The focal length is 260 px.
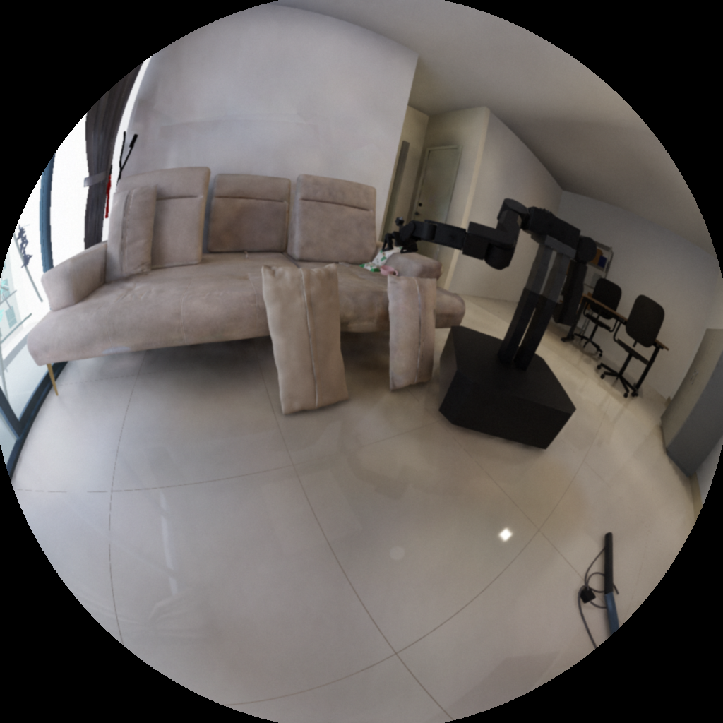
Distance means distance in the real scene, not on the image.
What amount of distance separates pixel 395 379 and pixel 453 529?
2.168 feet

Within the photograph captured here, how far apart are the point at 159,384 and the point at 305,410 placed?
648mm

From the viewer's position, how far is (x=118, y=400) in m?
0.687

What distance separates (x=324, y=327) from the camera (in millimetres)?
865

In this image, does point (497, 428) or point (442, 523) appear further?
point (497, 428)

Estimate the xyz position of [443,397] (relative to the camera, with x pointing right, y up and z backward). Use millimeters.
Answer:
(332, -147, -989)

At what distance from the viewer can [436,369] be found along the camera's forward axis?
1369 mm

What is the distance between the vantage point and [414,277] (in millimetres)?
1051

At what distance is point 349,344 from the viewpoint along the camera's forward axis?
1432 millimetres

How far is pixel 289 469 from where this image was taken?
0.692 meters

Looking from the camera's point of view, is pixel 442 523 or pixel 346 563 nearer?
pixel 346 563

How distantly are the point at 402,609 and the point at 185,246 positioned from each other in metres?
1.703

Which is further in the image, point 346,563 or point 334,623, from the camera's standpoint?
point 346,563

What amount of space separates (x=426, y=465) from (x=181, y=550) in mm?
776

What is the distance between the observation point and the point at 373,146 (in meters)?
1.688

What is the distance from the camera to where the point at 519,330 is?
95.3 cm

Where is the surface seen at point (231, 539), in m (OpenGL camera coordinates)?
(-0.319, -0.436, -0.462)
